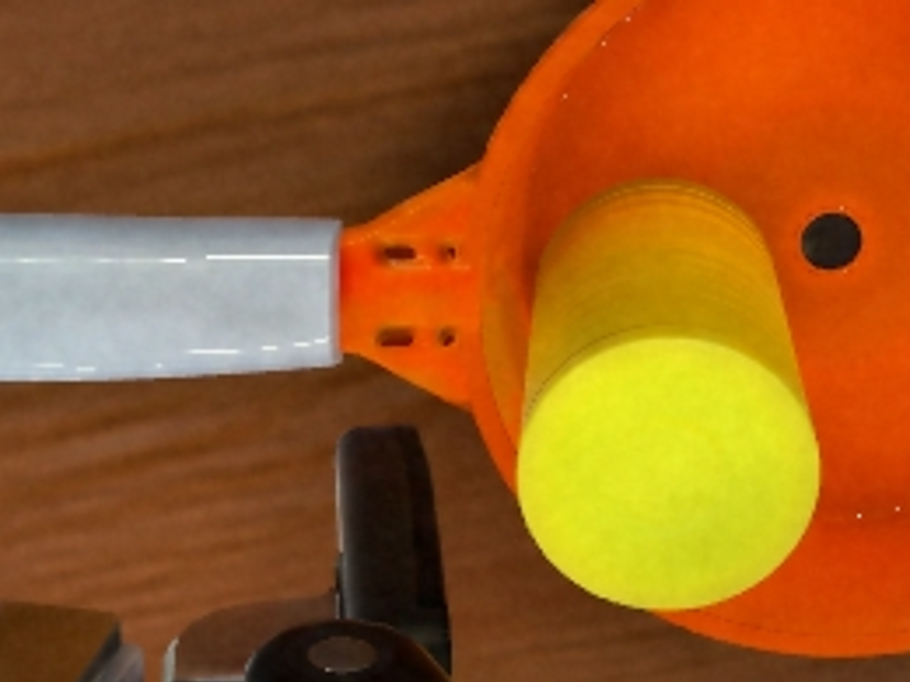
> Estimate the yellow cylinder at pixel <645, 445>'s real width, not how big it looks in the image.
1.1 in
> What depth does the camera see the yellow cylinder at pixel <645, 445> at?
7.7 in
